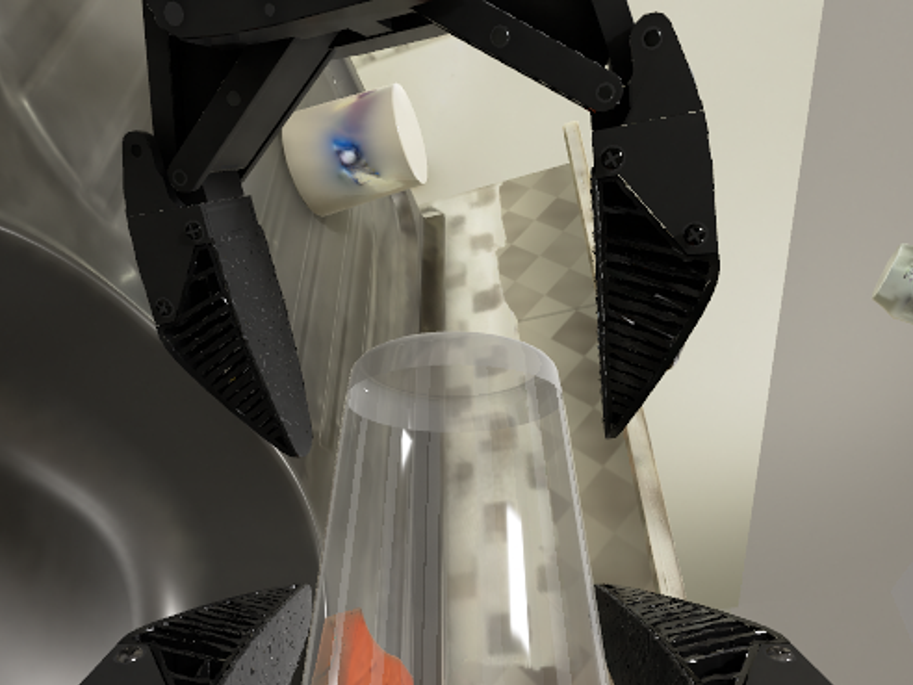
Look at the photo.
Q1. How wide should I open the fingers to get around the painted cup in cm? Round it.
A1. 10

Q2. Depth estimate for the painted cup, please. Use cm. Round it.
A2. 44

